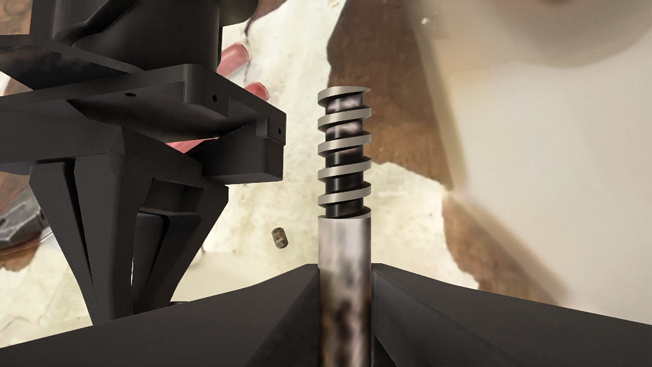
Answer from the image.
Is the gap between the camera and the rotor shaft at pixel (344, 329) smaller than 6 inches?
Yep
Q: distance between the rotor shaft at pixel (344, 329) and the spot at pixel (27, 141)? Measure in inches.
6.7 inches
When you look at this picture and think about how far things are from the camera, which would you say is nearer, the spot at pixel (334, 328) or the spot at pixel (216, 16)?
The spot at pixel (334, 328)
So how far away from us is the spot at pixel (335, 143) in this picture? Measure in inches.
3.3 inches
